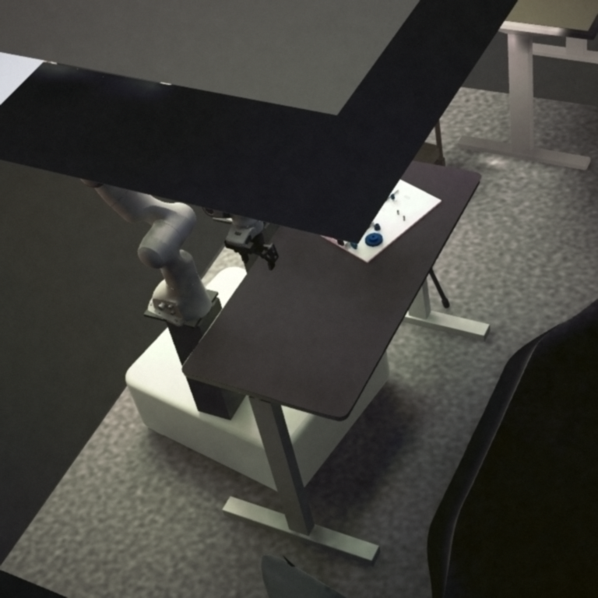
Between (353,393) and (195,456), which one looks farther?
(195,456)

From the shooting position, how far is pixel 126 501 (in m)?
4.550

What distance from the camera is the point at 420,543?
4.203m

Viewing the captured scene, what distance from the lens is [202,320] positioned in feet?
13.029

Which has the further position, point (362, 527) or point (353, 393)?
point (362, 527)

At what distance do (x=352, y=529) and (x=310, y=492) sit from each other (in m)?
0.238

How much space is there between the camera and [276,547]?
4.292m

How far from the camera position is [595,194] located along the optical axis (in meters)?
5.314

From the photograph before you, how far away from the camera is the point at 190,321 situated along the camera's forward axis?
3.960 metres

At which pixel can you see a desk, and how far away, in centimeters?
(518,42), 510.3 centimeters

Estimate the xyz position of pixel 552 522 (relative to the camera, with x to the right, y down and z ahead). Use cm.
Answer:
(89.7, 78.9, 417.6)

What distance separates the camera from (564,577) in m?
4.018

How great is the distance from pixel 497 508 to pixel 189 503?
3.805 ft

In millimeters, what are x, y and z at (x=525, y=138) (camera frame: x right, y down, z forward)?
(1051, -745, 5465)

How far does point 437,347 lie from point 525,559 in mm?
1047

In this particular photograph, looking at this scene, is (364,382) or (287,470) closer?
(364,382)

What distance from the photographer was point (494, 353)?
476.3 cm

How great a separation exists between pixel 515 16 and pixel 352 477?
207.6 cm
